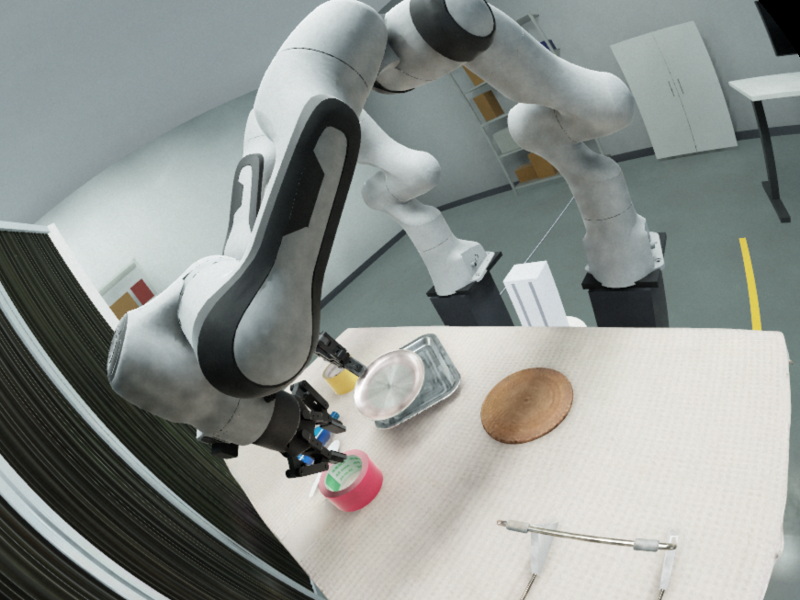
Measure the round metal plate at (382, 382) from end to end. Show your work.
True span ~ 14.2 cm
Edge pixels: (359, 414), (418, 355)
Span in the image = sqrt((418 - 359)**2 + (414 - 355)**2) = 83 px
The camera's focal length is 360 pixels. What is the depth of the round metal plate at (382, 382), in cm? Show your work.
Distance from the camera = focal length * true span / span in the image = 360 * 14.2 / 83 = 61.6 cm
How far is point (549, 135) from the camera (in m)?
0.490
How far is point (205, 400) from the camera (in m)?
0.314
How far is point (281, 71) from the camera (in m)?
0.261
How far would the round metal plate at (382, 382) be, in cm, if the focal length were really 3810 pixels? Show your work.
Distance from the camera = focal length * true span / span in the image = 3810 * 14.2 / 83 = 651.8 cm
